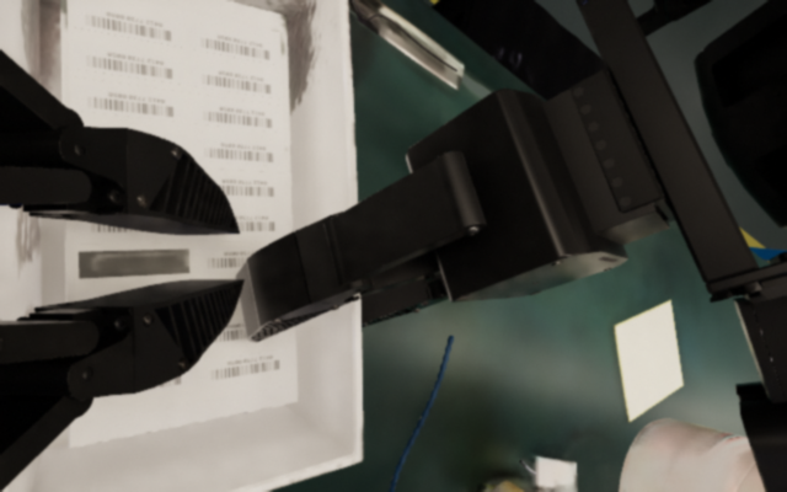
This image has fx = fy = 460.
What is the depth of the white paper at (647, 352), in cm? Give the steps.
Actual span ≈ 9.7 cm
Edge pixels: (641, 312), (656, 404)
Apparent span = sqrt((656 - 641)^2 + (404 - 312)^2) = 93 px
Distance = focal length * actual span / apparent span = 460 * 9.7 / 93 = 48.0 cm
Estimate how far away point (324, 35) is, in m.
0.22
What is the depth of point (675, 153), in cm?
12.5
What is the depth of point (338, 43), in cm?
20.7
